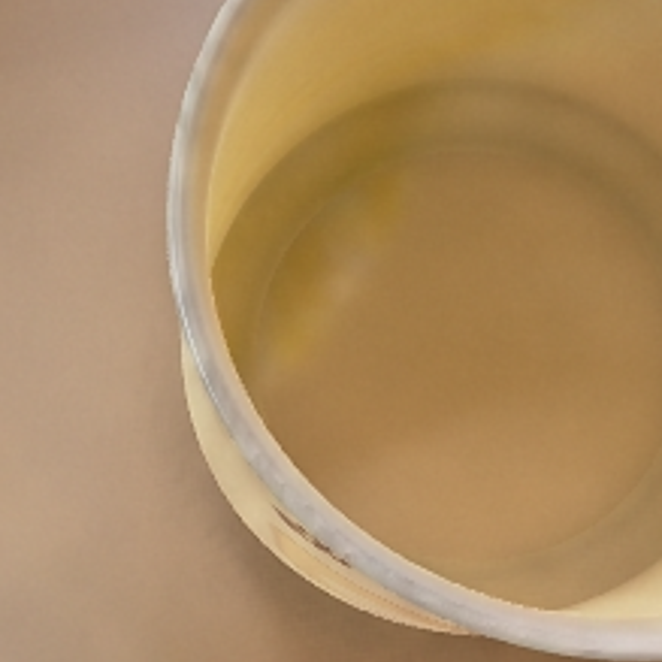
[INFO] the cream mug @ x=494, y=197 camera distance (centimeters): 24
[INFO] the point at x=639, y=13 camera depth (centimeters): 21
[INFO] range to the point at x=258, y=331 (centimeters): 23
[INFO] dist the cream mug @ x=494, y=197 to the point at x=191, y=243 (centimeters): 10
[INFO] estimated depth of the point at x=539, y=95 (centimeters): 24
